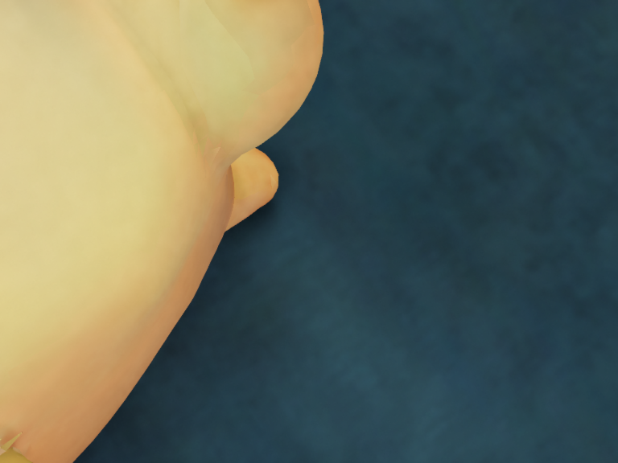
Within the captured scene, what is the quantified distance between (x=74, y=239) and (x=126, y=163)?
11 millimetres

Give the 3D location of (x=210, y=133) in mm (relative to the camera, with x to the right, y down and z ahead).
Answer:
(-13, -13, 122)

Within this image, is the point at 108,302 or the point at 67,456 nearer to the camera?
the point at 108,302

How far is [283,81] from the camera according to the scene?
11.5cm

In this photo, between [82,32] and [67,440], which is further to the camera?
[67,440]

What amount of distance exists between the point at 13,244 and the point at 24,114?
0.015 metres

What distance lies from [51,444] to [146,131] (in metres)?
0.050

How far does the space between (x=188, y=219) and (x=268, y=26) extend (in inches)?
1.09

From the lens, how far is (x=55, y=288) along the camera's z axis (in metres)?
0.109

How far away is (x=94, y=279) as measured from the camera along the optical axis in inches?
4.38

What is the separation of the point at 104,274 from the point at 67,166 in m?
0.014

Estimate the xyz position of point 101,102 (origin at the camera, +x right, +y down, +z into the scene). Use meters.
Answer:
(-0.025, -0.016, 0.109)

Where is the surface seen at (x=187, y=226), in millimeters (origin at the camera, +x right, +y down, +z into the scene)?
(-16, -1, 121)

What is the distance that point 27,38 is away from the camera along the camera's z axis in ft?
0.351

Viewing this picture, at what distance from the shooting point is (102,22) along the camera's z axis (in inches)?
4.49

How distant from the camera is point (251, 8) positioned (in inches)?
4.32

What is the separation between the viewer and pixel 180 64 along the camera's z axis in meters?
0.117

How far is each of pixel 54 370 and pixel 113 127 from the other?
32 millimetres

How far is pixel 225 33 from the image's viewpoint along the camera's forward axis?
0.112m

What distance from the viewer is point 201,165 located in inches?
4.86
